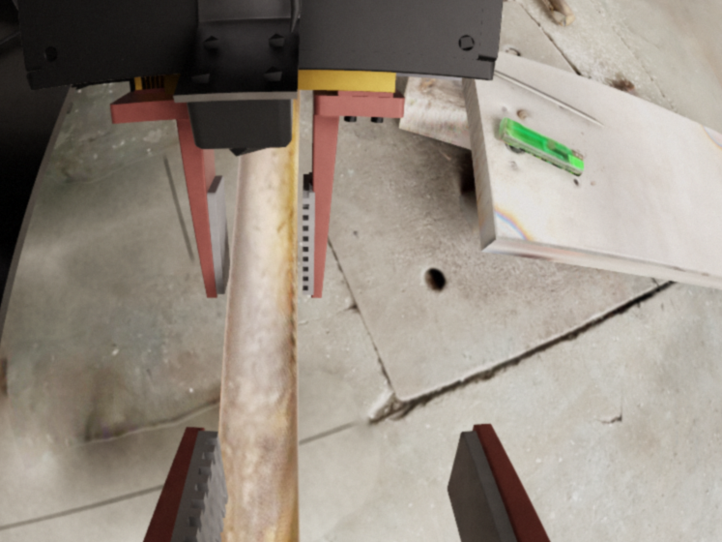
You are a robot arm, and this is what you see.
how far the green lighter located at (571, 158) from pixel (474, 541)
approximately 38.3 centimetres
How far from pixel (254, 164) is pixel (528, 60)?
approximately 37.0 centimetres
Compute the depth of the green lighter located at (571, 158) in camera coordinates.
approximately 39.9 centimetres
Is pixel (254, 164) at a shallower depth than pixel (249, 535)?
no
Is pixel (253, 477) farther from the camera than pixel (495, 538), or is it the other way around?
pixel (253, 477)
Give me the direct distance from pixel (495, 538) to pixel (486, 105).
approximately 39.1 centimetres
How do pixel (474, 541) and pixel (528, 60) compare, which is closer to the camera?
pixel (474, 541)
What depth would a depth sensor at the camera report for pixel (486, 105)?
approximately 40.7 centimetres
